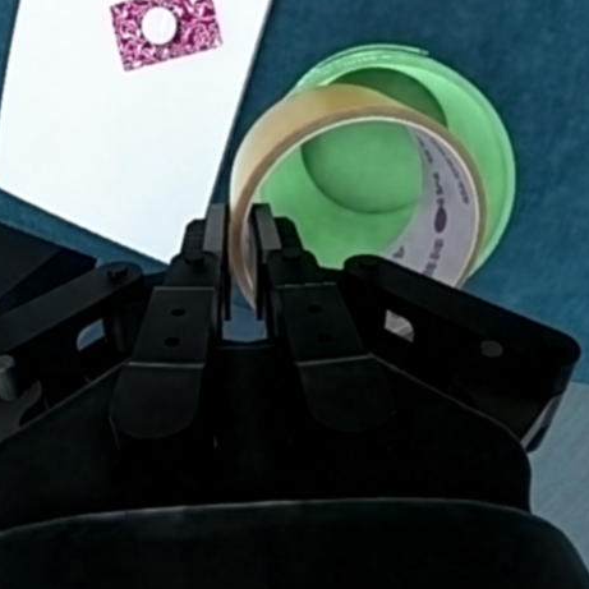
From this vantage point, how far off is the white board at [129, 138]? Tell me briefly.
Maybe 14.3 inches.

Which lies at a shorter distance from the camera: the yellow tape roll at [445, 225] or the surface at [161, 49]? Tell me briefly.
The yellow tape roll at [445, 225], by the look of it.

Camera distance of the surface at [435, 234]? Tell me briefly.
Approximately 7.3 inches.

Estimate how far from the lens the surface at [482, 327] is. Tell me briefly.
About 3.6 inches.

